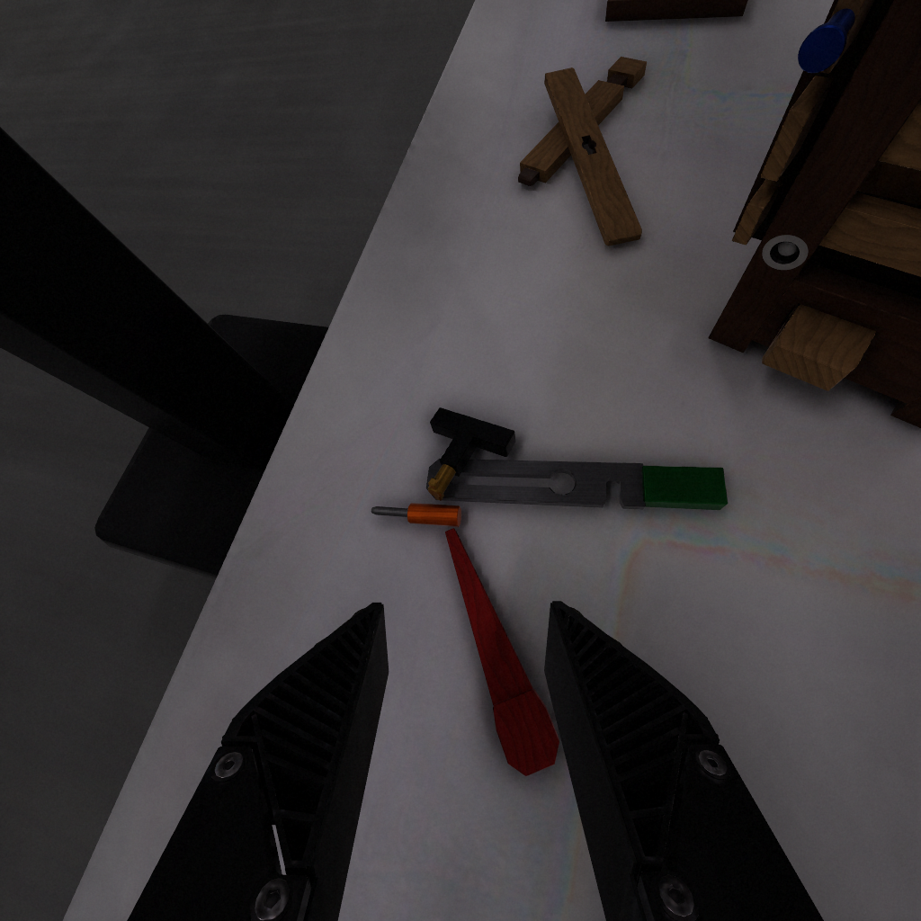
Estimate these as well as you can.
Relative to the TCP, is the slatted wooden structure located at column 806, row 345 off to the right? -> yes
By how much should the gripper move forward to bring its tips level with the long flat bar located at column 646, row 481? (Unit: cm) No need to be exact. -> 8 cm
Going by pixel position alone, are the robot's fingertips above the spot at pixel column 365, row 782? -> yes
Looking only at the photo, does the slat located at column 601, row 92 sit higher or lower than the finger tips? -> higher
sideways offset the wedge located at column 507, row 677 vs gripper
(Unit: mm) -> right by 18 mm
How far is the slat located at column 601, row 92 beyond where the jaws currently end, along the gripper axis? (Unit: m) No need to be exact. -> 0.29 m
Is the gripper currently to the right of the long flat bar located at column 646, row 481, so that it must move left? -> no
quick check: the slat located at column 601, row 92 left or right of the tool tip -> right
